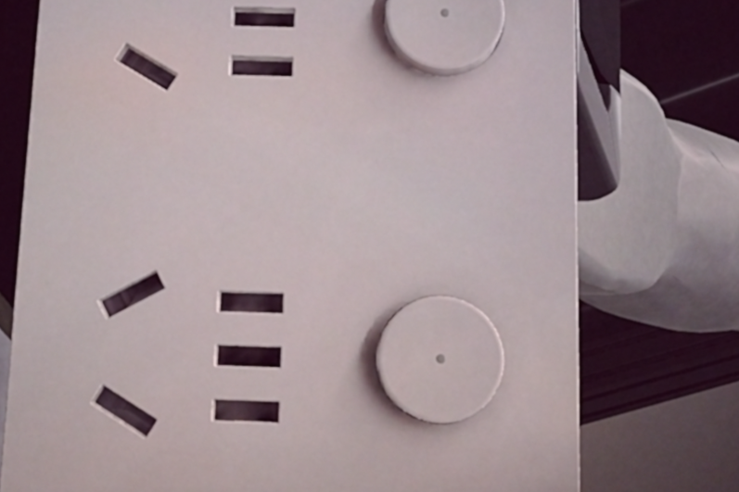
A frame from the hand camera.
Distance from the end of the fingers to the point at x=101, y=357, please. Something like 32 millimeters.
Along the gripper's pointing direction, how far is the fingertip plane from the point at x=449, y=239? Around 27 millimeters to go.
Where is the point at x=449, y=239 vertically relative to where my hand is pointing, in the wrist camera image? Jog 18 millimeters up.
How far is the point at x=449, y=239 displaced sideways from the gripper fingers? About 15 millimeters to the right.
